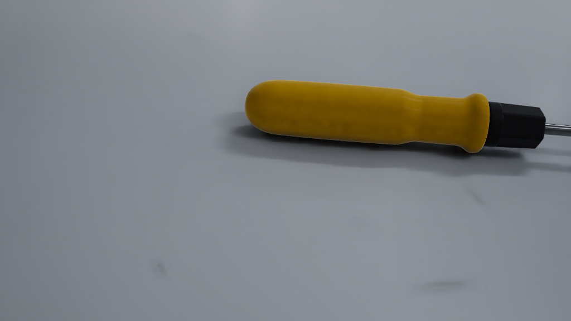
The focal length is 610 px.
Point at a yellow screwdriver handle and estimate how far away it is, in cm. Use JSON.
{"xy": [456, 125], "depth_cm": 19.0}
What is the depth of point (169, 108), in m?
0.211
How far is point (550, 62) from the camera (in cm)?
27.0
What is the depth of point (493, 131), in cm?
19.0
